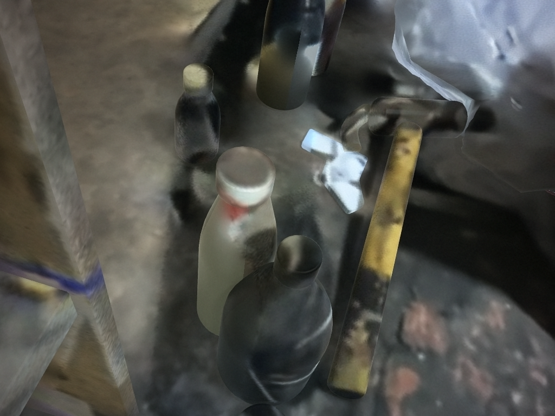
**Question:** I'm wondering how far the slim dark bottle near (189, 112) is from the hammer near (387, 117).
A. 20 centimeters B. 34 centimeters
**Answer:** A

**Question:** Given the slim dark bottle near (189, 112) and the dark rounded container, return the one farther from the camera.
A. the dark rounded container B. the slim dark bottle
**Answer:** B

**Question:** Work out how far the dark rounded container near (264, 344) is from the white irregular scrap near (350, 199).
A. 14 centimeters B. 22 centimeters C. 9 centimeters D. 33 centimeters
**Answer:** B

**Question:** I'm trying to tell which is farther from the camera, the white irregular scrap or the grey-green bottle near (250, 245).
A. the white irregular scrap B. the grey-green bottle
**Answer:** A

**Question:** Width across the slim dark bottle near (189, 112), please.
A. 1 centimeter B. 2 centimeters C. 4 centimeters D. 7 centimeters
**Answer:** C

